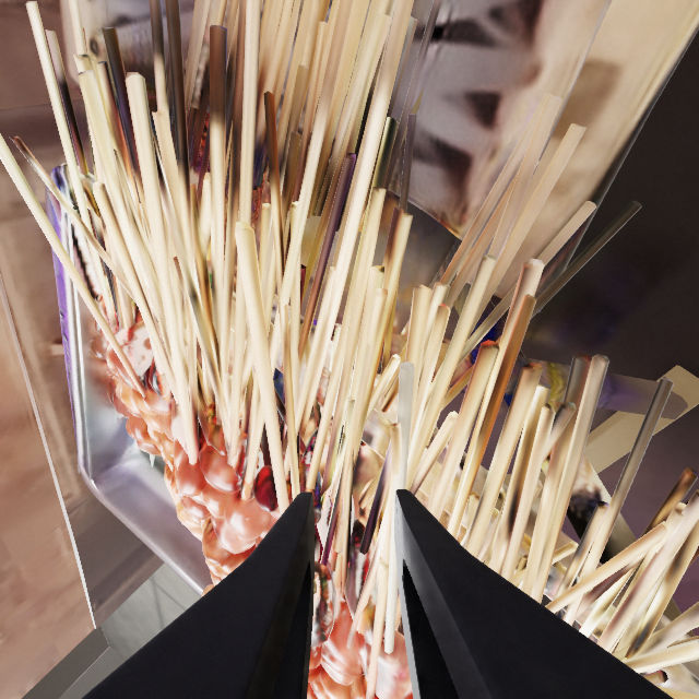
**What depth does the camera see the spot at <570, 442> at? No need to be exact.**
around 12 cm

**What depth does the camera see the bare wooden skewer @ <315, 14> at? No need to be exact.**
around 17 cm

**What depth does the camera see the spot at <334, 7> at? No need to be exact.**
around 17 cm

**What depth does the camera see the spot at <481, 535> at? No need to be exact.**
around 13 cm

**What depth does the camera see the spot at <431, 502> at? No need to be exact.**
around 14 cm

**What depth does the camera see the spot at <487, 9> at? No need to be exact.**
around 14 cm

